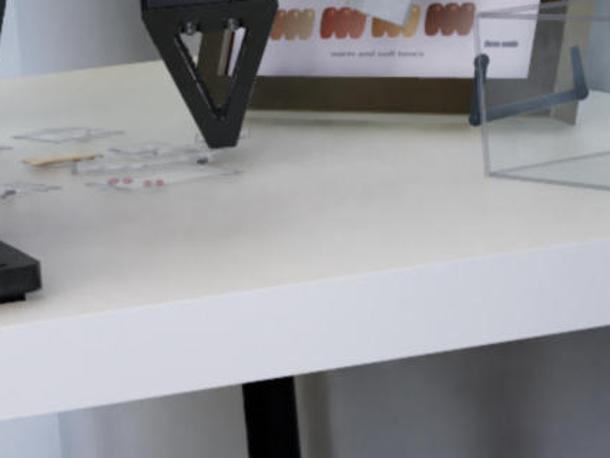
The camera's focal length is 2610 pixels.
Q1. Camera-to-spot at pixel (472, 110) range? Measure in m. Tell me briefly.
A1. Roughly 1.19 meters.

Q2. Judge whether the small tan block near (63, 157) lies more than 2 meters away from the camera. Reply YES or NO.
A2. NO.

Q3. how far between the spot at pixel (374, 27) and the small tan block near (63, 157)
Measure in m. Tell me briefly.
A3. About 0.20 meters apart.

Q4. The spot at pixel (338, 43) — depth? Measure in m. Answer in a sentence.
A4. I'd say 1.46 meters.

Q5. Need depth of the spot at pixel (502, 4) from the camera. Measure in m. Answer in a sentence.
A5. I'd estimate 1.38 meters.

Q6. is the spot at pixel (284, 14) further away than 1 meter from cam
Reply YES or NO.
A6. YES.

